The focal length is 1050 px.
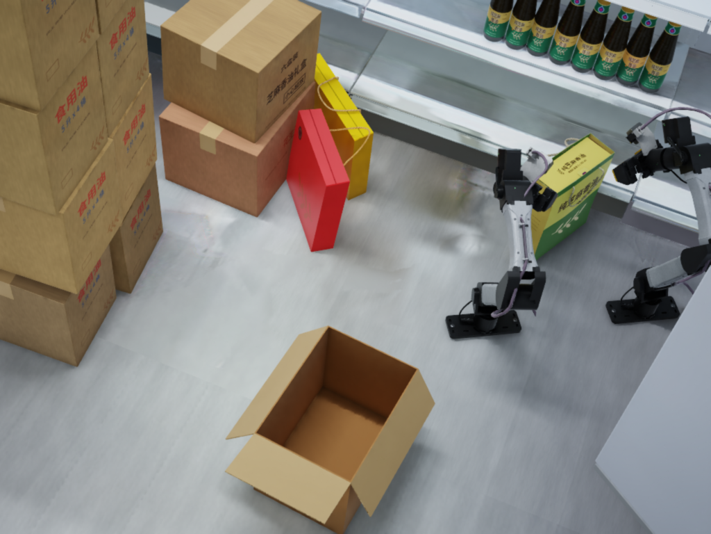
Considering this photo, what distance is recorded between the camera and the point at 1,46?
73.55 inches

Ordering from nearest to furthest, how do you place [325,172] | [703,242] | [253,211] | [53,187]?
[53,187] → [703,242] → [325,172] → [253,211]

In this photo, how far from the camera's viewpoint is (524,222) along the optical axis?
2.473 metres

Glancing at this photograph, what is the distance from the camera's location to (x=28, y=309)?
2.497 meters

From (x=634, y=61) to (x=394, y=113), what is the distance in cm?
72.6

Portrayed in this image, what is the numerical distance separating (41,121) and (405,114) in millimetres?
1396

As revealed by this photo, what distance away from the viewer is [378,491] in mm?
2316

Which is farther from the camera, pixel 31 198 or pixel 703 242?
pixel 703 242

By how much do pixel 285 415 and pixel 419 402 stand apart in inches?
12.39

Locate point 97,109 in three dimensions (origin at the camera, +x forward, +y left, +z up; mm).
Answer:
(2222, 545, 332)

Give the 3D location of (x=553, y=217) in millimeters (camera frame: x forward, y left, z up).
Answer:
(2850, -535, 135)

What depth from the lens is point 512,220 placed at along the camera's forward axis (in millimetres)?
2477

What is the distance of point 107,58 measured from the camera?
220.1 cm

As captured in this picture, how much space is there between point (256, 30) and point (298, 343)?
82.4 cm

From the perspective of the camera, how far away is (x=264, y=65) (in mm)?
2636

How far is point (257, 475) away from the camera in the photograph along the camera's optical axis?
220.6 centimetres

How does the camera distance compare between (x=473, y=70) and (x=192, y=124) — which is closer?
(x=192, y=124)

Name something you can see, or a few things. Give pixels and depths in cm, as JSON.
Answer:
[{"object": "open brown carton", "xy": [316, 414], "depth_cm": 261.8}, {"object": "yellow green container", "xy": [569, 205], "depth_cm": 287.3}, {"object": "red gift box", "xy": [316, 192], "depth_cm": 283.6}]
